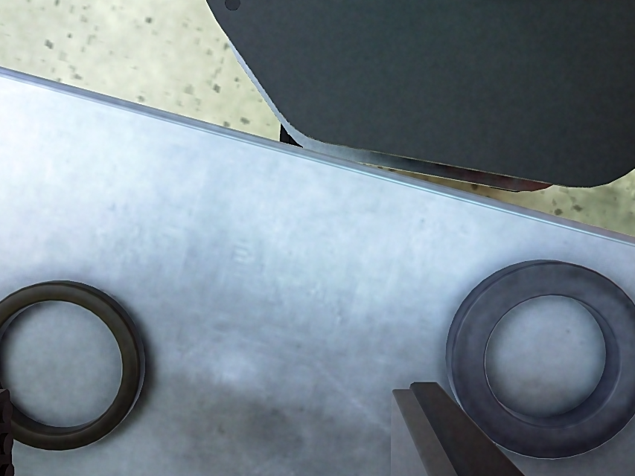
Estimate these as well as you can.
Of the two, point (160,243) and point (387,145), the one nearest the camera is point (160,243).
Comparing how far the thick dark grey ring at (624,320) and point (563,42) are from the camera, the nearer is the thick dark grey ring at (624,320).
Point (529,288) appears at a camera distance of 0.126 metres.
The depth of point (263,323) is 0.132 metres.
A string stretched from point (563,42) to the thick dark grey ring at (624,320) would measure 0.455 metres.
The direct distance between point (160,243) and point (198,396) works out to 0.034 metres.
